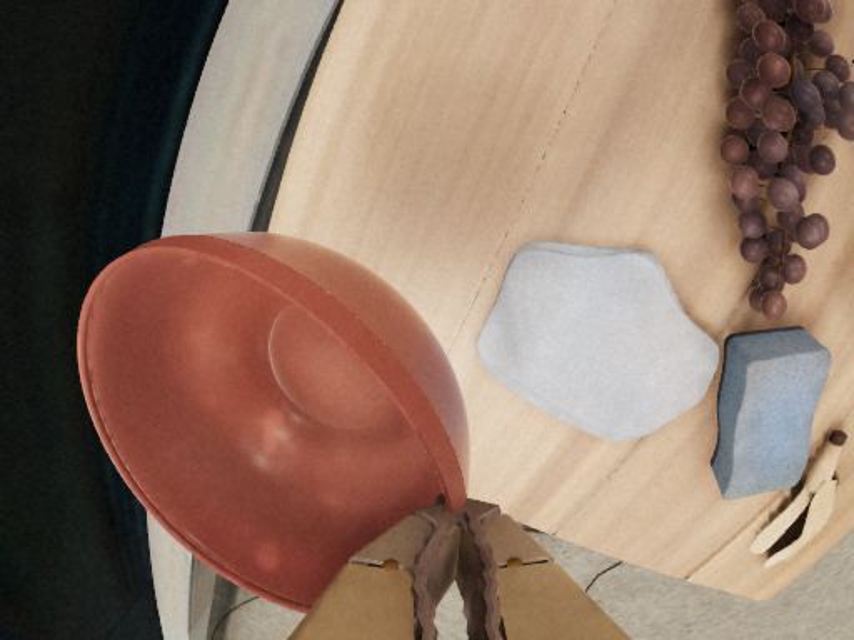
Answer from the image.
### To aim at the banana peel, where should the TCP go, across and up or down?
Right: 30.8cm, down: 12.4cm.

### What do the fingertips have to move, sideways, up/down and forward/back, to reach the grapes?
Right: 17.0cm, up: 8.7cm, forward: 8.5cm.

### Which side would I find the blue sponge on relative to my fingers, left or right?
Right.

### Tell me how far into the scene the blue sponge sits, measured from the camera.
About 21.2cm.

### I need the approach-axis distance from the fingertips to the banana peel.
About 7.7cm.

